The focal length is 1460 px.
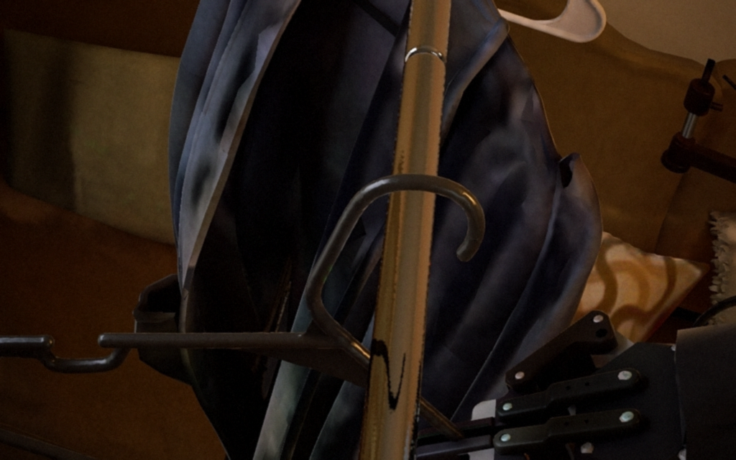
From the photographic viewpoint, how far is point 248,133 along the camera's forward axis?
51.49 inches

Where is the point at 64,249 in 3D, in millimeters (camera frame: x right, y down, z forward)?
(-465, 29, 2241)

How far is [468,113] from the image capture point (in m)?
1.01

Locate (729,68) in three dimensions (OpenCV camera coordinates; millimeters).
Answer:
(568, -254, 2301)

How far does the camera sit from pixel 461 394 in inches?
43.12

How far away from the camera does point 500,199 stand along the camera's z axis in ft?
3.30

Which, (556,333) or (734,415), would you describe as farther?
(556,333)

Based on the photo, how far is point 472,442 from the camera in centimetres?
67.0

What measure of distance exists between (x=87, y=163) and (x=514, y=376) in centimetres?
166.7

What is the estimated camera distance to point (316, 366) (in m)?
0.66

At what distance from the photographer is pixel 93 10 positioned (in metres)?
2.31

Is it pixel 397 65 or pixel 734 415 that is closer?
pixel 734 415

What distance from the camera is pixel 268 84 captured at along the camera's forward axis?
4.096 ft

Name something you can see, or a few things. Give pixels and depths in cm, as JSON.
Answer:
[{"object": "dark coat hanger", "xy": [335, 341], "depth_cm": 64.2}, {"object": "white coat hanger", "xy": [588, 16], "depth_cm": 124.1}, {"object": "clothes rack", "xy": [404, 287], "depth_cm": 62.8}]

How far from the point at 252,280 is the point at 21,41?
0.96m

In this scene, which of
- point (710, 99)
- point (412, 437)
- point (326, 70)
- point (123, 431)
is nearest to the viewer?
point (412, 437)

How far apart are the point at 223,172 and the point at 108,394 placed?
929 millimetres

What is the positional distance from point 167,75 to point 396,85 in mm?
1278
